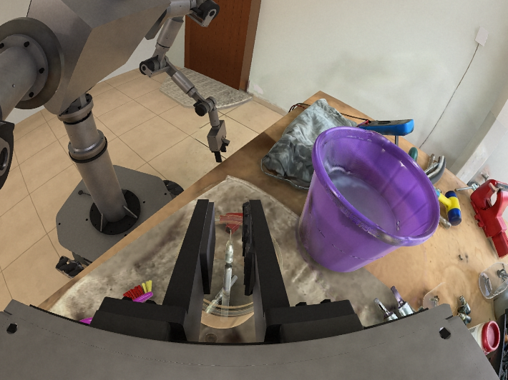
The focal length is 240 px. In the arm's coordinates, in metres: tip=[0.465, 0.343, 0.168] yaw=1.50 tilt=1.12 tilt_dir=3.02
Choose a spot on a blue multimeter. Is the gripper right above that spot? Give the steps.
Blue multimeter: at (395, 129)
Spot straight below the gripper: (216, 290)
Gap right in the image ≈ 0.348 m
Gap up in the image ≈ 0.273 m
Image right, in the arm's axes = (cos(yaw), sin(yaw)) = (cos(1.50), sin(1.50)) = (0.071, 0.997)
Image up, in the arm's axes = (-sin(yaw), cos(yaw)) = (-0.997, 0.071)
Move = gap right × image right + gap up × image up = 0.348 × (0.071, 0.997) + 0.273 × (-0.997, 0.071) = (-0.247, 0.366) m
New position = tip + move = (0.465, 0.343) + (-0.247, 0.366) = (0.218, 0.709) m
Distance to move = √((-0.247)² + 0.366²) = 0.442 m
Lined up (within 0.02 m)? 0.442 ≥ 0.02, so no
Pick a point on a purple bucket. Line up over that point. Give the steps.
Purple bucket: at (375, 213)
Spot straight below the gripper: (216, 290)
Gap right in the image ≈ 0.207 m
Gap up in the image ≈ 0.079 m
Image right, in the arm's axes = (cos(yaw), sin(yaw)) = (cos(1.50), sin(1.50)) = (0.071, 0.997)
Image up, in the arm's axes = (-sin(yaw), cos(yaw)) = (-0.997, 0.071)
Move = gap right × image right + gap up × image up = 0.207 × (0.071, 0.997) + 0.079 × (-0.997, 0.071) = (-0.064, 0.212) m
New position = tip + move = (0.465, 0.343) + (-0.064, 0.212) = (0.401, 0.555) m
Distance to move = √((-0.064)² + 0.212²) = 0.221 m
Lined up before moving (within 0.02 m)? 0.221 ≥ 0.02, so no
